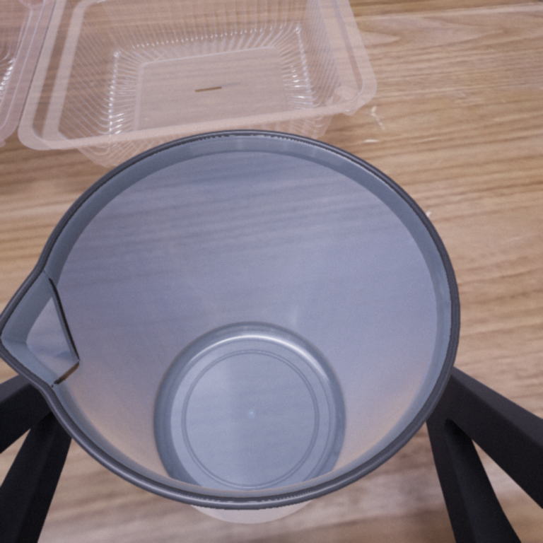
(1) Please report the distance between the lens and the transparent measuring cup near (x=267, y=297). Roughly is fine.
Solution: That's 15 centimetres.
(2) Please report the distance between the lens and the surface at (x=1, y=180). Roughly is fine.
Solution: That's 21 centimetres.
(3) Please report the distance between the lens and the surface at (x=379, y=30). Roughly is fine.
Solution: That's 29 centimetres.
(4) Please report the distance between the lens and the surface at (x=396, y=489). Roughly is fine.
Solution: That's 15 centimetres.
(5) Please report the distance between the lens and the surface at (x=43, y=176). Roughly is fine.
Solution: That's 21 centimetres.
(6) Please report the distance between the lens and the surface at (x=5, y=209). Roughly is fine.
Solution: That's 20 centimetres.
